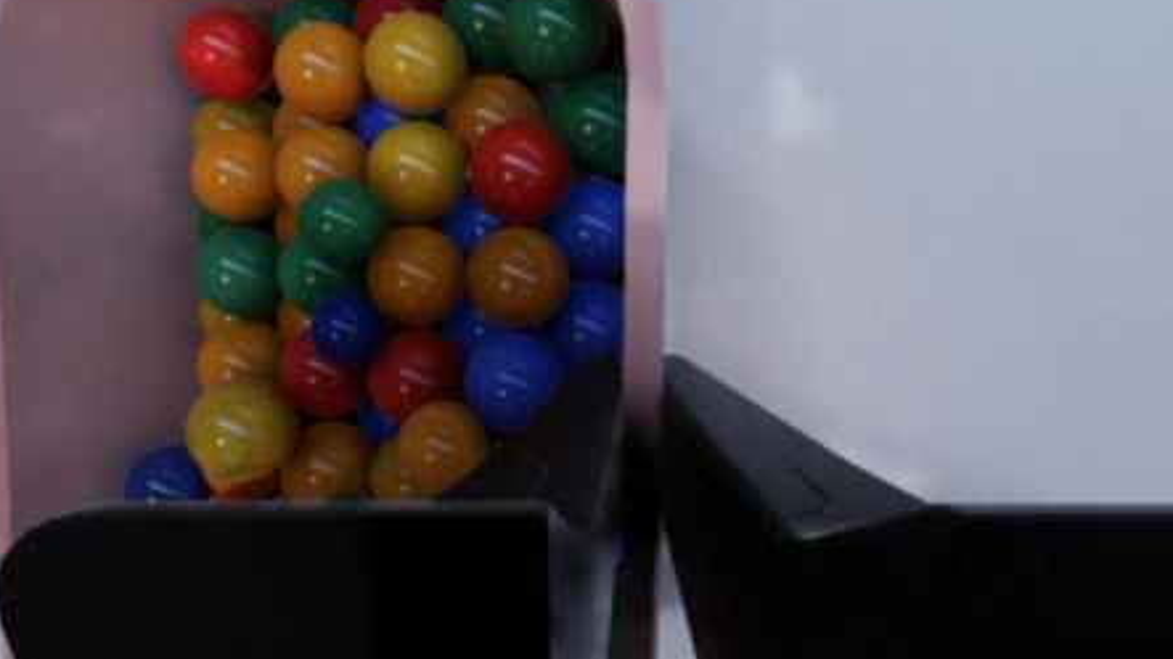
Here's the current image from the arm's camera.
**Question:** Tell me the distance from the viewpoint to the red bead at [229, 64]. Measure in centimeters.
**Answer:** About 14cm.

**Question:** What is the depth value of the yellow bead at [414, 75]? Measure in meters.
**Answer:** About 0.12m.

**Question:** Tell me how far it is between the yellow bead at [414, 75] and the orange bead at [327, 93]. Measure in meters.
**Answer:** About 0.02m.

